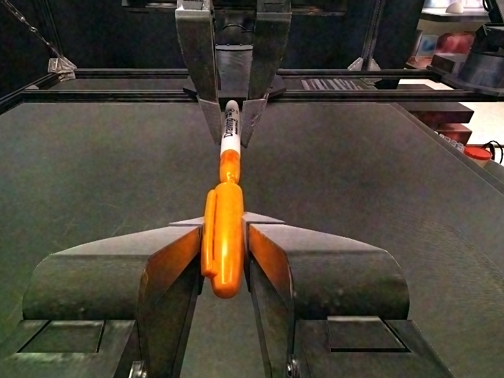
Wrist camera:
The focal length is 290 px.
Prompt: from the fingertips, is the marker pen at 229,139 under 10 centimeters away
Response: yes

